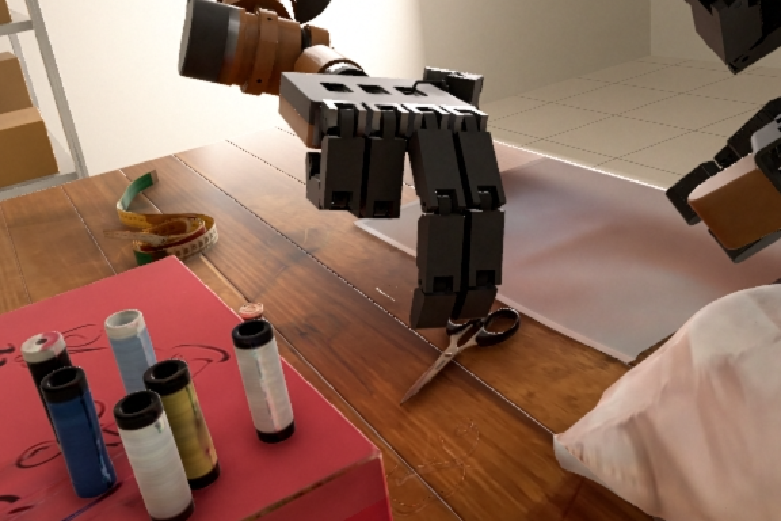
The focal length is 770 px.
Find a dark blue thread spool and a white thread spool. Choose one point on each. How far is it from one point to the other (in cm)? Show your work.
Dark blue thread spool: at (92, 452), depth ≈ 33.2 cm
White thread spool: at (271, 411), depth ≈ 34.8 cm
Gap across the image ≈ 7.6 cm
Depth gap = 34.8 - 33.2 = 1.6 cm
Distance = sqrt(gap across the image^2 + depth gap^2) = sqrt(7.6^2 + 1.6^2) = 7.8 cm
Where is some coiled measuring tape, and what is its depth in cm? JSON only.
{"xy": [179, 227], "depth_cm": 92.0}
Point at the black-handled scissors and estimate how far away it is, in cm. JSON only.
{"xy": [458, 330], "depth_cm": 61.5}
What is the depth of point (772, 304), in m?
0.419
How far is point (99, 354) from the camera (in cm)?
45.9
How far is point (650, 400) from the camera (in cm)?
41.0
